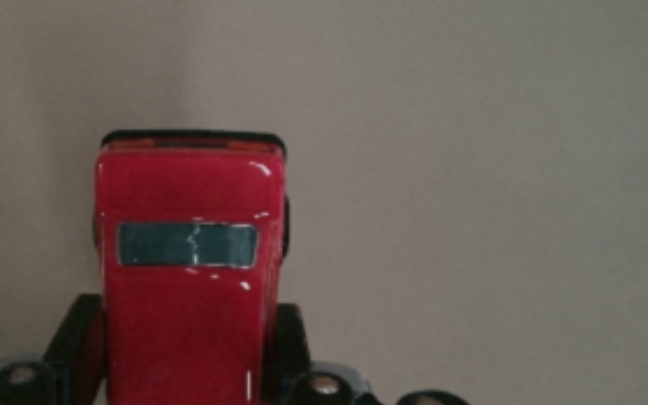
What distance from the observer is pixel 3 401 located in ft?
0.32

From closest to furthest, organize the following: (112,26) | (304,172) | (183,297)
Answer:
(183,297), (112,26), (304,172)

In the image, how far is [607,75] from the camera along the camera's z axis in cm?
24.2

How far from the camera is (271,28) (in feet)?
0.70

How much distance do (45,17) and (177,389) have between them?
140 millimetres

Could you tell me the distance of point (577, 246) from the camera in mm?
258

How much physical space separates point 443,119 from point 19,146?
6.07 inches

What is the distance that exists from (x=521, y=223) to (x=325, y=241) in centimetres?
7.6

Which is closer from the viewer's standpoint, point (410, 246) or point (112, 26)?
point (112, 26)

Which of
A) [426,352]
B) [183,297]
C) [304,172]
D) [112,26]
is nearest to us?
[183,297]

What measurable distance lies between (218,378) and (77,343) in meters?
0.03

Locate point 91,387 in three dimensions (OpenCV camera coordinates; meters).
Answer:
(-0.055, 0.044, 0.138)

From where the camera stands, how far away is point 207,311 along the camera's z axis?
0.13 metres

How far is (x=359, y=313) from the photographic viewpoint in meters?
0.25

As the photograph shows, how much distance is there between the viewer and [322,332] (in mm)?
248

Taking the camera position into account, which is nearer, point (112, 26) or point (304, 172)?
point (112, 26)

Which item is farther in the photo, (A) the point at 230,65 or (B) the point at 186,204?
(A) the point at 230,65

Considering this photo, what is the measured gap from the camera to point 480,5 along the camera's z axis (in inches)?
8.91

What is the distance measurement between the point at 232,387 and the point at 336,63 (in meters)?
0.13

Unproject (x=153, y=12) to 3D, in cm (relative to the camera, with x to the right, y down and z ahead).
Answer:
(-5.9, -6.5, 20.5)

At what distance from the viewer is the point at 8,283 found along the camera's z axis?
219 millimetres

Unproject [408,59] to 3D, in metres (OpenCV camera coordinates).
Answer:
(0.029, -0.051, 0.226)

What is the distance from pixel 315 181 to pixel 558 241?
0.10 m
